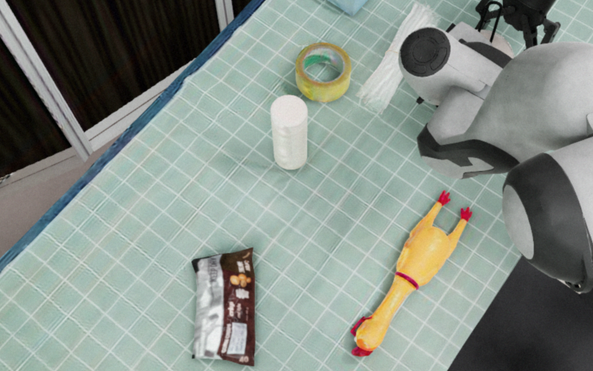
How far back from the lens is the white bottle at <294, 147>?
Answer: Somewhere near 116.9 centimeters.
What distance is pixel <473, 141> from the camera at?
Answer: Roughly 78.5 centimeters.
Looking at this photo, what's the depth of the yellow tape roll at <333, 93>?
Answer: 128.3 centimeters.
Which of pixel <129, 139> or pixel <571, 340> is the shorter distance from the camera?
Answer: That would be pixel <129, 139>.
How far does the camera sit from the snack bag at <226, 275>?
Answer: Roughly 113.4 centimeters.
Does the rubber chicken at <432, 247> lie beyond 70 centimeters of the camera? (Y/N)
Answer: Y.
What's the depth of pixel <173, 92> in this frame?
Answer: The camera is 131.7 centimeters from pixel <173, 92>.
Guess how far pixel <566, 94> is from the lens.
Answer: It's roughly 60.3 centimeters from the lens.
